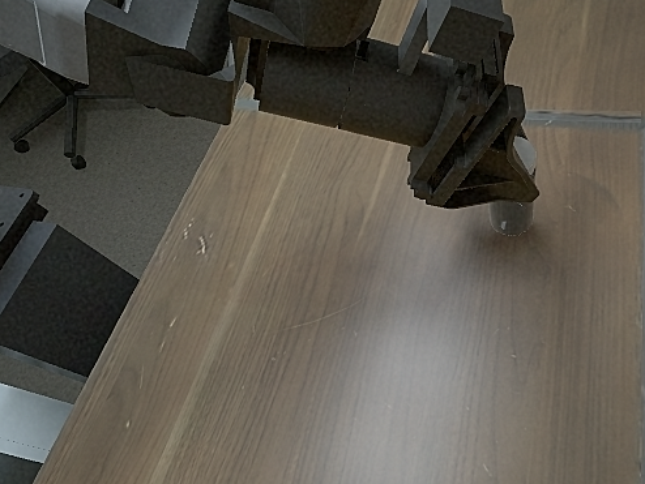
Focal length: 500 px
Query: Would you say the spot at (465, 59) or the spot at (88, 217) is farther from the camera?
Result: The spot at (88, 217) is deeper.
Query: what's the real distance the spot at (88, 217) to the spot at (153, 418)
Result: Estimated: 166 centimetres.
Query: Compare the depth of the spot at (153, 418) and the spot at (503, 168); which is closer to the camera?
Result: It looks like the spot at (503, 168) is nearer.
